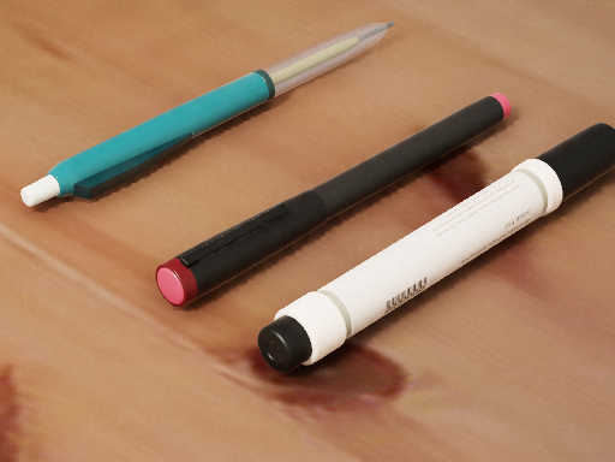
Check whether the distance from the camera to the black pen at (220, 253) exceeds 0.27 m. Format: JSON
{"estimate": true}

Say the depth of the teal pen at (97, 165). I need it in m. Format: JSON
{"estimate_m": 0.663}

Does the white marker at (417, 271) appear deeper in the image than the point at (272, 0)? Format: JSON
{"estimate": false}

